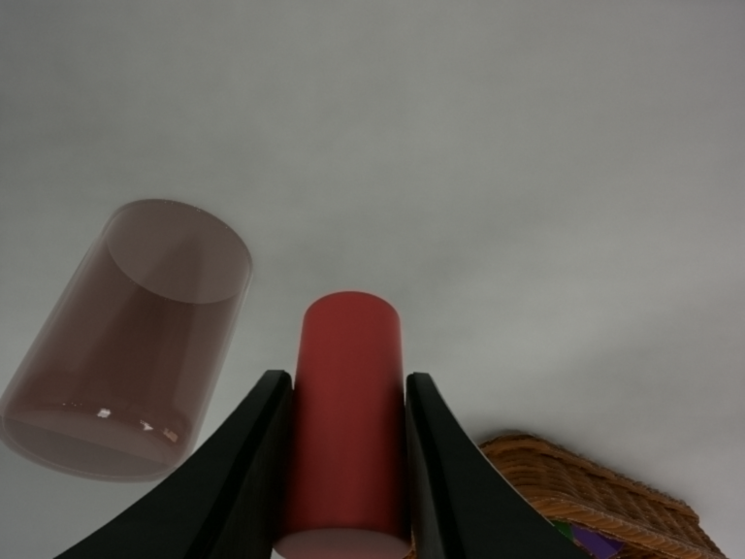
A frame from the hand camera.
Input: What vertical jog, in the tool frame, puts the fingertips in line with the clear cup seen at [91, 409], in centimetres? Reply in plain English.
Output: In the gripper frame, the vertical correction needed to align with the clear cup seen at [91, 409] is 1 centimetre down.
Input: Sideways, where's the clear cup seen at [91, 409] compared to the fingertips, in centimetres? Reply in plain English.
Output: The arm's lateral step to align the jaws with the clear cup seen at [91, 409] is 7 centimetres left.
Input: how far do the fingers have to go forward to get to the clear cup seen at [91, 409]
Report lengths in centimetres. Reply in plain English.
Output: The remaining forward travel before the fingers are even with the clear cup seen at [91, 409] is 1 centimetre.
